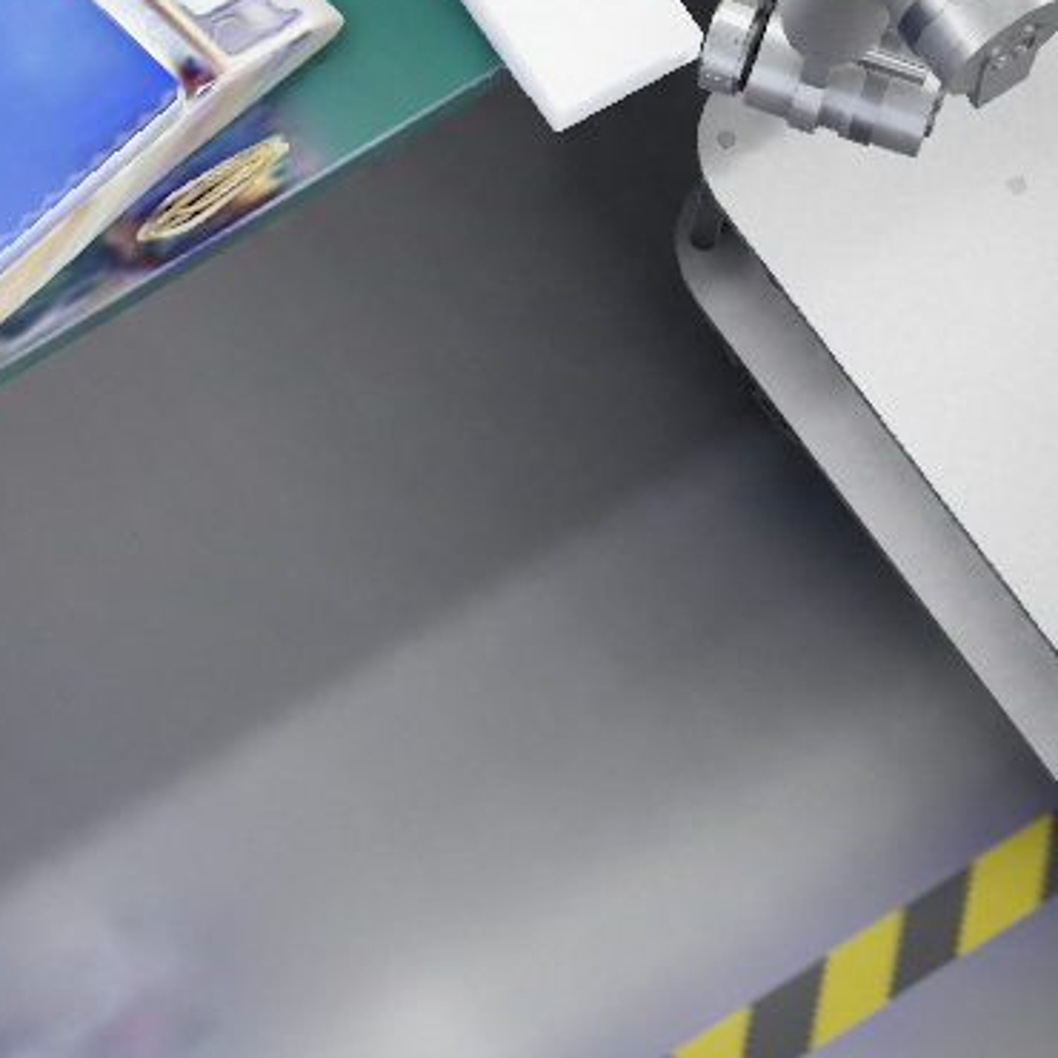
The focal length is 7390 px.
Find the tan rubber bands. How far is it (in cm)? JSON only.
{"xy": [238, 170], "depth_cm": 457.1}
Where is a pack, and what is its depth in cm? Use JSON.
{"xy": [570, 10], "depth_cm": 455.9}
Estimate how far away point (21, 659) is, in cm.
523.3
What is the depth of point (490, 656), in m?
5.243
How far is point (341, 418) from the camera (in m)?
5.313
